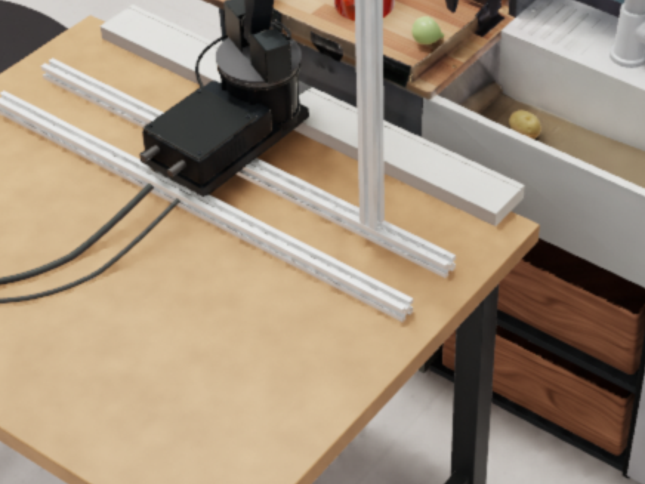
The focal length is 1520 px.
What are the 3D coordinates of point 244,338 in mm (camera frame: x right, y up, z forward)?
(-79, -99, 1590)

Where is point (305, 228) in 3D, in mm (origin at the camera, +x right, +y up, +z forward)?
(-18, 15, 1706)

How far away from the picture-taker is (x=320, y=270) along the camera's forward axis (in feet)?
5.365

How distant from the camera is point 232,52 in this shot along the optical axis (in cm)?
175.8

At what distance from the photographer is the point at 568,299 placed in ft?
6.413

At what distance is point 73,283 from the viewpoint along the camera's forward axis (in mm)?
1649

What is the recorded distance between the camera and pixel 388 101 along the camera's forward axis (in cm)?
192.4

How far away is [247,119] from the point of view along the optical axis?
1.726 meters

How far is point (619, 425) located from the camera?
2033mm

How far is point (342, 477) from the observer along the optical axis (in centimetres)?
209.9
